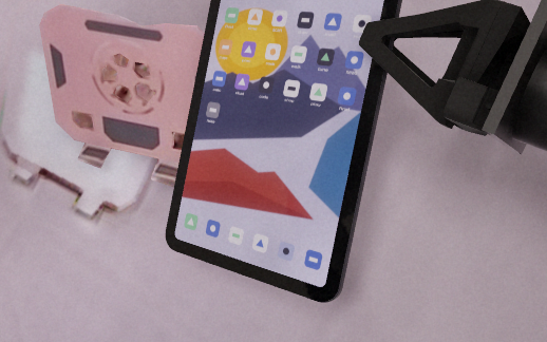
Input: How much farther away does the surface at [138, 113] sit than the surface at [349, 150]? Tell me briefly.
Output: Roughly 0.12 m farther from the camera.
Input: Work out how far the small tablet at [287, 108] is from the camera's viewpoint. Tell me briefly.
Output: I'd estimate 0.36 m.
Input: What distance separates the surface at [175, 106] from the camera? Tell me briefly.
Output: Close to 0.45 m.
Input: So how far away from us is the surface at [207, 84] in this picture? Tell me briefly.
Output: Depth: 0.40 m.
